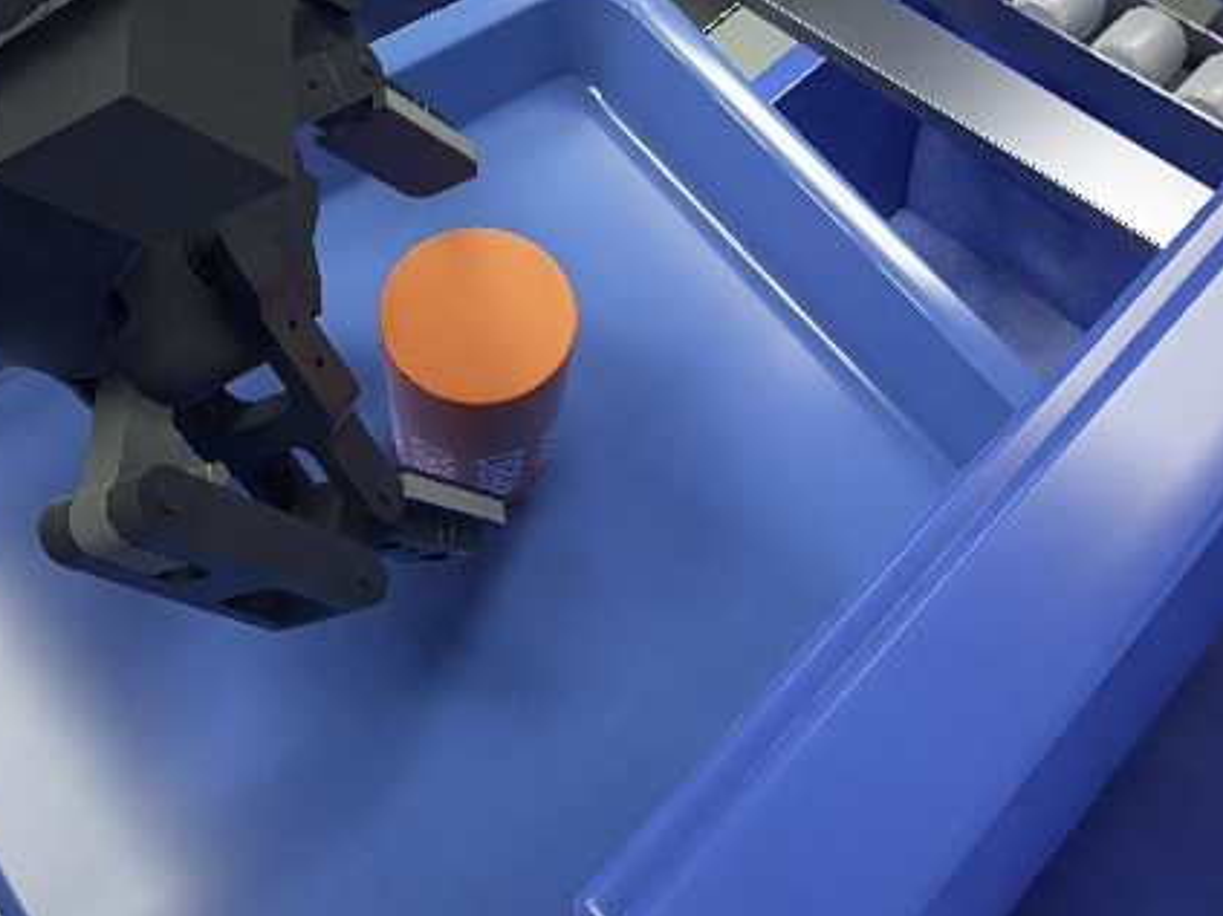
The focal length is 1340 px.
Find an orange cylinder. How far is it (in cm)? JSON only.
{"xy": [443, 351], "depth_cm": 29.1}
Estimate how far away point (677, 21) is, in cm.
39.3
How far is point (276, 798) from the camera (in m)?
0.32
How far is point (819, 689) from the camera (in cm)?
13.4
